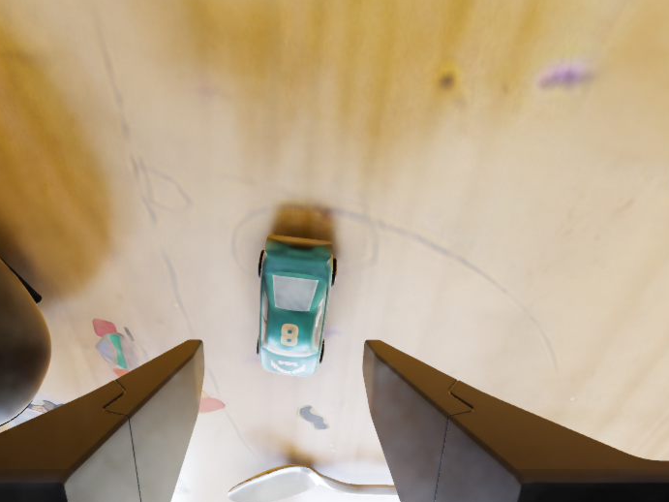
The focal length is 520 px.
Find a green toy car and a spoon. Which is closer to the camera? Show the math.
Green toy car: at (293, 296), depth ≈ 16.3 cm
Spoon: at (253, 489), depth ≈ 27.9 cm
Comparison: 16.3 < 27.9
Answer: green toy car
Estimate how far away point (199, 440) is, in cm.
27.3
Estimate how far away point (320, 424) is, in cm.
24.6
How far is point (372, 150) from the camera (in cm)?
14.6
